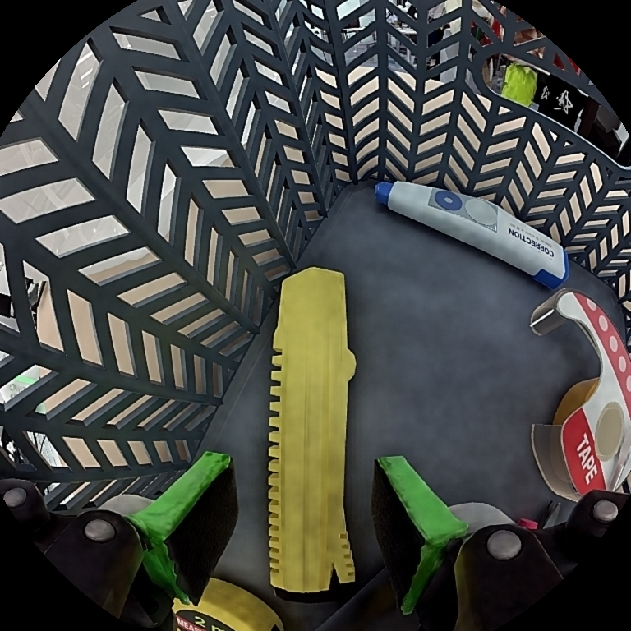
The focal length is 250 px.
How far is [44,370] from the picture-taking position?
13.2 centimetres

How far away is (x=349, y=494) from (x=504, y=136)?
16.0 cm

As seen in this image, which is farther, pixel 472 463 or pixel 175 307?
pixel 175 307

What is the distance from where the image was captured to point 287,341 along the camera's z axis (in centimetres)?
8.4

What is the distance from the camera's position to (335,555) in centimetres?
5.7

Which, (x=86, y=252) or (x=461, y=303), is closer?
(x=86, y=252)

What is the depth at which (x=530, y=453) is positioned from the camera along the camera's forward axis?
0.066 metres

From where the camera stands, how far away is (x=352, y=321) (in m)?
0.102

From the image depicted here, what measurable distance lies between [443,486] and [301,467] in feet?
0.184

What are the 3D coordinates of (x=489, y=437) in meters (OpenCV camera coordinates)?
(0.069, 0.048, 0.074)

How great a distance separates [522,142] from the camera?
0.202 ft

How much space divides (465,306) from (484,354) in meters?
0.022

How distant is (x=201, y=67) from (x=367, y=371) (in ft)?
0.356

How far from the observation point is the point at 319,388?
0.077 m

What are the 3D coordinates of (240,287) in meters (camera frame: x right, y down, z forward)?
(-0.026, -0.009, 0.083)

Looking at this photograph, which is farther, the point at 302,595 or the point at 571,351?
the point at 571,351

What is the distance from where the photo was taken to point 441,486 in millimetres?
71

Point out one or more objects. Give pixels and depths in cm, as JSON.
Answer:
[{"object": "blue-grey basket", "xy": [442, 315], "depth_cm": 9.6}, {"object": "white correction tape", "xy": [522, 246], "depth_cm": 8.2}]
